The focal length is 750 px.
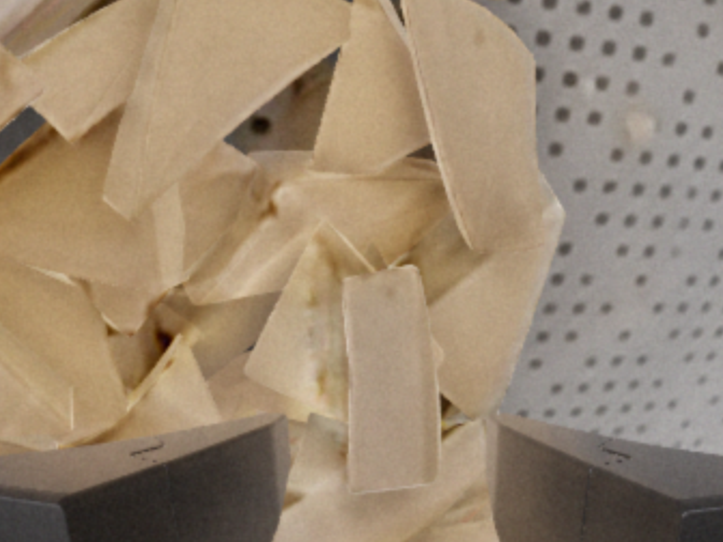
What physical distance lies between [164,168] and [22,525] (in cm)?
7.9

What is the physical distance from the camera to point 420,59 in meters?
0.143

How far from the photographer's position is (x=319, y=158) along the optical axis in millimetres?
160

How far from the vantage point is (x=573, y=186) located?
195 millimetres

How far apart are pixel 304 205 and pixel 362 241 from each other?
0.066 ft

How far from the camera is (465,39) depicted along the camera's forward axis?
0.145 m

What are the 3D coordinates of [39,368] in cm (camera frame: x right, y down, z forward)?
(-6.6, 2.1, 14.5)

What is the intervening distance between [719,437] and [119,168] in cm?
22.9

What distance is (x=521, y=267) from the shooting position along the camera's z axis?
0.561ft

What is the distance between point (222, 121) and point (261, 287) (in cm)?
4.0

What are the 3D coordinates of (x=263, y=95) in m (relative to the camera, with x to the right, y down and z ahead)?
(-0.019, -0.033, 0.138)

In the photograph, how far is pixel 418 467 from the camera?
0.512 ft

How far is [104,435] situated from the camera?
0.155m

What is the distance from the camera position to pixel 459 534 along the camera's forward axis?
18.7cm

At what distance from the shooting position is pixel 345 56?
15.0 centimetres

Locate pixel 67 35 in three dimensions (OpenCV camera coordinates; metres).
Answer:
(-0.053, -0.041, 0.123)

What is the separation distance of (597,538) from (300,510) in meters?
0.098
